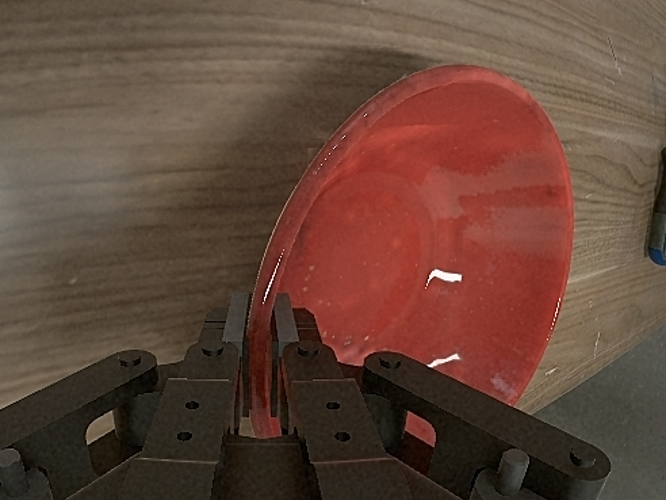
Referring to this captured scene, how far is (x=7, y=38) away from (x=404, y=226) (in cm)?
16.7

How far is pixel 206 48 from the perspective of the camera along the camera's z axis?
0.152 meters

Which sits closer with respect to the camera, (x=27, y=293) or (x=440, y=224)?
(x=27, y=293)

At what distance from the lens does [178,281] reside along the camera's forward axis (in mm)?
166

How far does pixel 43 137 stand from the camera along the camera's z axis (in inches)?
5.05

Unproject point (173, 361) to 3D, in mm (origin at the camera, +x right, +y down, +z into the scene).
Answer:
(-56, 39, 172)

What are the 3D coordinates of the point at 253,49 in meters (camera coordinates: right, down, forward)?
(-0.025, -0.067, 0.162)

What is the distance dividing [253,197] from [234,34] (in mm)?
56

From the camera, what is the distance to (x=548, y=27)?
0.262 meters

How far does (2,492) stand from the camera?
6.8cm

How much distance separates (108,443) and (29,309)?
5.9 centimetres

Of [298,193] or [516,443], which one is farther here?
[298,193]

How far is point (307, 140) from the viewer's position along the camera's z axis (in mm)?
184

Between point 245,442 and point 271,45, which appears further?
point 271,45

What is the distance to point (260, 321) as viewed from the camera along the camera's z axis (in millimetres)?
122

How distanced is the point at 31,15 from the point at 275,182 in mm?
99

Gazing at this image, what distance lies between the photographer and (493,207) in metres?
0.222

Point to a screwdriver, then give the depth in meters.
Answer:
(658, 245), 0.422 meters
